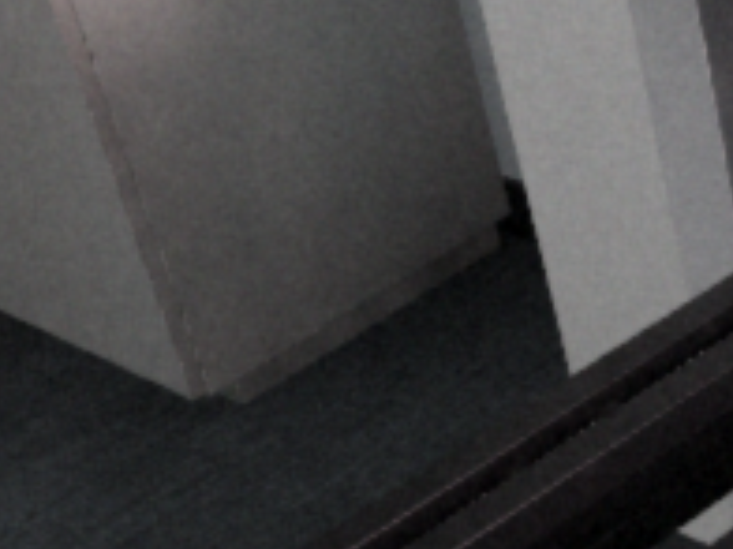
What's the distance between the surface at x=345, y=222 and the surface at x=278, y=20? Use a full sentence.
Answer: Going straight from the surface at x=345, y=222 to the surface at x=278, y=20 covers 0.23 m.
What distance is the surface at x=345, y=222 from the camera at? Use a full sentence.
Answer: Seen from the camera, the surface at x=345, y=222 lies at a depth of 2.10 m.
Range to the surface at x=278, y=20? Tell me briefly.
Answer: The depth of the surface at x=278, y=20 is 2.00 m.
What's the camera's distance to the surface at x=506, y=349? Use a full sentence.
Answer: In camera coordinates, the surface at x=506, y=349 has a depth of 2.05 m.
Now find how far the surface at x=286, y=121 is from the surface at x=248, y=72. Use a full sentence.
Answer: From the surface at x=248, y=72 to the surface at x=286, y=121 it is 0.07 m.
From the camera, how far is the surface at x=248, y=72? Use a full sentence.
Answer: The surface at x=248, y=72 has a depth from the camera of 1.99 m.
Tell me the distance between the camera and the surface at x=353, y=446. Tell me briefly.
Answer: The surface at x=353, y=446 is at a depth of 1.96 m.
